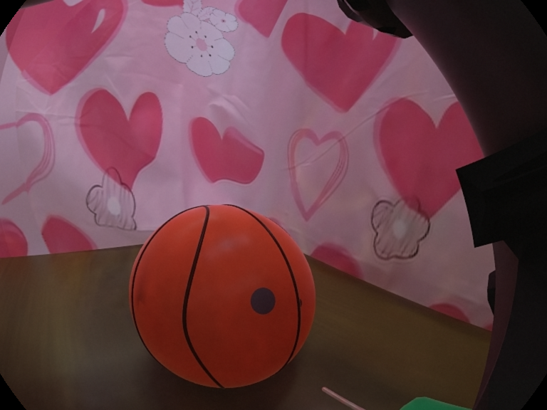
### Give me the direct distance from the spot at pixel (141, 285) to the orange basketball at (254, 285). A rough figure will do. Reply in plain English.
approx 2 inches

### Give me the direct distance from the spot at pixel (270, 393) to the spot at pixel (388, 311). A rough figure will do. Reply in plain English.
approx 7 inches

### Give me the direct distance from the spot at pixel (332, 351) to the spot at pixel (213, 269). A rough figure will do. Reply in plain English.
approx 6 inches

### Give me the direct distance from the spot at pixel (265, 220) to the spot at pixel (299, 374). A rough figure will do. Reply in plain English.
approx 5 inches

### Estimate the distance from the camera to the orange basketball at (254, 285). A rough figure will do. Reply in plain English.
Maybe 4 inches.

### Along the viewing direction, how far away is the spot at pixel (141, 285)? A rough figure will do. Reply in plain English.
Close to 4 inches.

